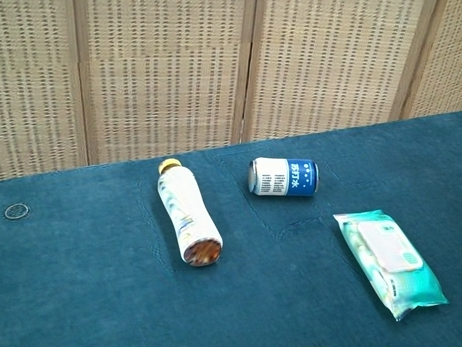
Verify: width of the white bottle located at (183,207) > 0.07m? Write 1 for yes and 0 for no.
0

